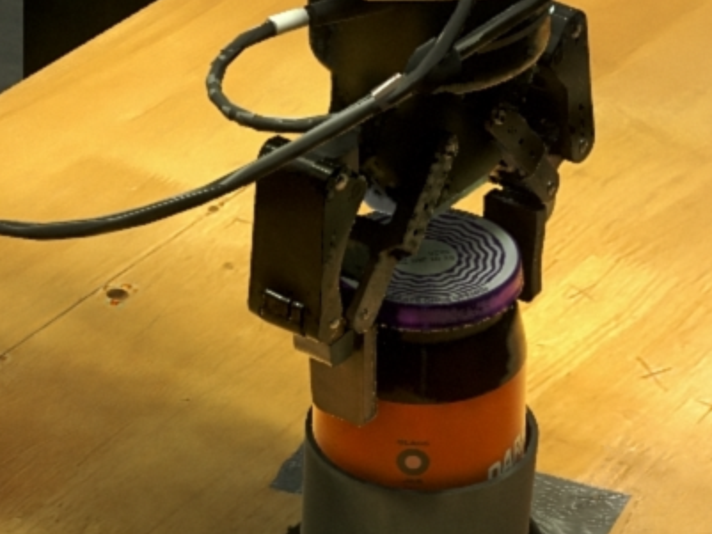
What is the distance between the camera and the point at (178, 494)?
about 110.0cm
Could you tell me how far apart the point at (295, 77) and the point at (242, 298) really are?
about 19.6cm
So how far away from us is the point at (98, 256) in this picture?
about 124.6cm
